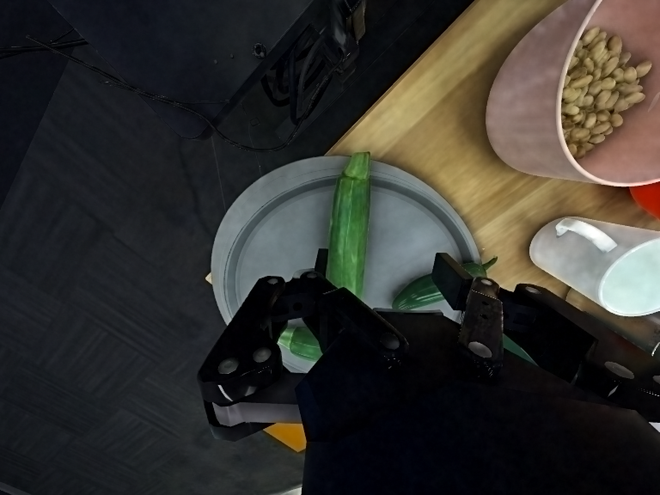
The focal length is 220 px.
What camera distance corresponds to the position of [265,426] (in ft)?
0.239

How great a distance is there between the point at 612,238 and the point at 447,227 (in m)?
0.121

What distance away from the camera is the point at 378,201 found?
240 millimetres

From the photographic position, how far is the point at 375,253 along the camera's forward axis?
10.34 inches

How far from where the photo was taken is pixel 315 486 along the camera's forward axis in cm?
4.1

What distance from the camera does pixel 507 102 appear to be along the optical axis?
165 mm

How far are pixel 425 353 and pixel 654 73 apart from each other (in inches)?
11.58

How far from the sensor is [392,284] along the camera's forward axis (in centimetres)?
27.7

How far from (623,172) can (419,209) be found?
142mm

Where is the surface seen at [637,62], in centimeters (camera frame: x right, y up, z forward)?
(24.4, 14.7, 17.7)

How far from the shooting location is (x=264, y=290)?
0.101m

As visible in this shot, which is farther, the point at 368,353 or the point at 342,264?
the point at 342,264

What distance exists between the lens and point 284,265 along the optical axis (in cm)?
27.3

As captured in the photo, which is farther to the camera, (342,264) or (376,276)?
(376,276)

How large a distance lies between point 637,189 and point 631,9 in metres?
0.144

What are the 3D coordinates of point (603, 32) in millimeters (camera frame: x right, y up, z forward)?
(211, 166, 171)

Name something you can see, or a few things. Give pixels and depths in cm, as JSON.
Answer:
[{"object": "white cup", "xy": [617, 251], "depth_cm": 17.3}]
